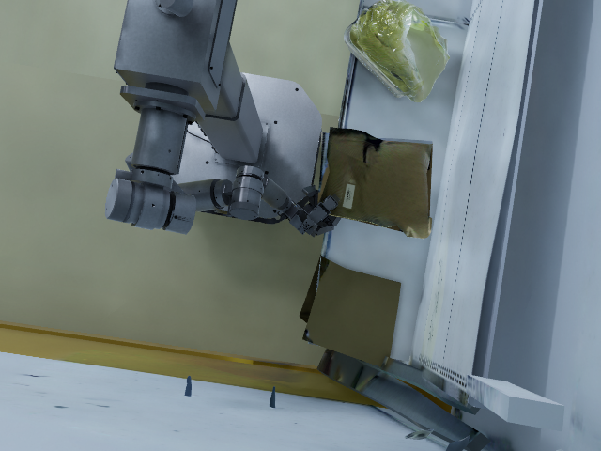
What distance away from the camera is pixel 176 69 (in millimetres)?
1517

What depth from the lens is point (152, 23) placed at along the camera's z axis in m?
1.529

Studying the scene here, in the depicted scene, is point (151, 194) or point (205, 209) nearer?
point (151, 194)

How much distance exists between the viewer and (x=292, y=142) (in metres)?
2.824

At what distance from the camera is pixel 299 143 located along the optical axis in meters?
2.823

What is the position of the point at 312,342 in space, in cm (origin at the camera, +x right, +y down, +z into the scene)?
(3.1, 31.2, 207.5)

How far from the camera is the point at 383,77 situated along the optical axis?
6.606 feet

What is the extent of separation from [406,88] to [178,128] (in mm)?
696

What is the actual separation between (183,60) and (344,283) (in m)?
0.812

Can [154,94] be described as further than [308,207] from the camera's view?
No

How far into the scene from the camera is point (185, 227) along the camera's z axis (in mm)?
1596

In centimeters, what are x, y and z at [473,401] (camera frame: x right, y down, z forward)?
(27.7, 28.2, 124.5)

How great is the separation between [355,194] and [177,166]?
1.684 ft

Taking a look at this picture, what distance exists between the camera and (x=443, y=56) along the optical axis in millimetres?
1949

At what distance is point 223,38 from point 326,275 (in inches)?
28.35

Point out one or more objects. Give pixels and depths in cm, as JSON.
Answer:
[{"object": "flat brown package", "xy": [376, 194], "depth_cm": 195.7}]

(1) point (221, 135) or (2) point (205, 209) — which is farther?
(1) point (221, 135)

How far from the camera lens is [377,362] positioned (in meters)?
2.064
